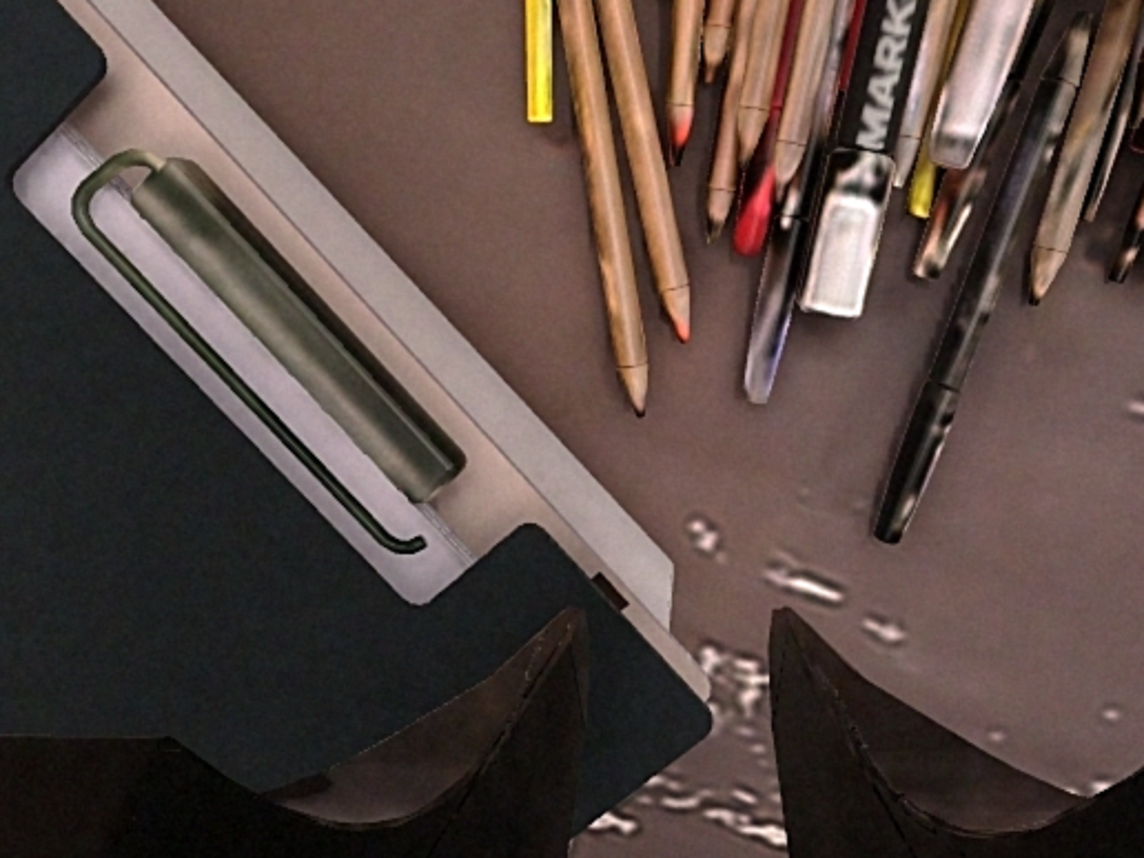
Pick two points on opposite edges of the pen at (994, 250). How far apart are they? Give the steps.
True size ≈ 14.5 cm
Endpoints: (884, 543), (1084, 11)
Apparent size = √((1084 - 884)² + (543 - 11)²) = 568 px
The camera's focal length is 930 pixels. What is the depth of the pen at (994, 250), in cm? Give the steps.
Distance from the camera = focal length × true size / apparent size = 930 × 14.5 / 568 = 23.7 cm
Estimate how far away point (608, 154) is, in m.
0.243
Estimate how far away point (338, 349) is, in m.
0.187
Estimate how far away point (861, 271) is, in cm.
23.5
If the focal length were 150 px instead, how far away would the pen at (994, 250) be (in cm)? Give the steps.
Distance from the camera = focal length × true size / apparent size = 150 × 14.5 / 568 = 3.8 cm
